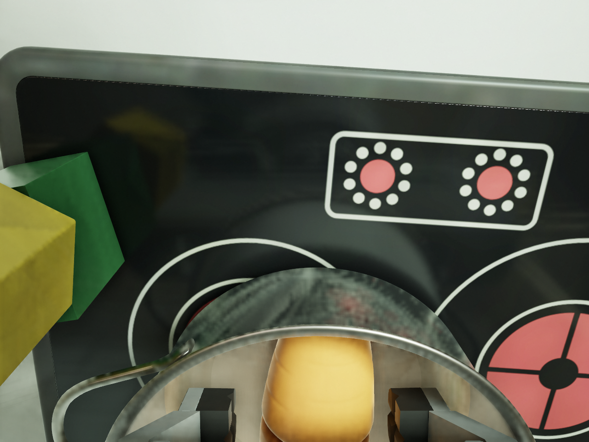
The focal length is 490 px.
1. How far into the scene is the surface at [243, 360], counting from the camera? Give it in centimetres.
Roughly 17.9 centimetres
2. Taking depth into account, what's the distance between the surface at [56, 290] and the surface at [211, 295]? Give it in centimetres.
Roughly 6.1 centimetres
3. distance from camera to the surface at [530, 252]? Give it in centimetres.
Roughly 16.3 centimetres
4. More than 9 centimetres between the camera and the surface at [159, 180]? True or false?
True
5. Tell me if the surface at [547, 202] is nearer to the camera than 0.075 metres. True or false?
False
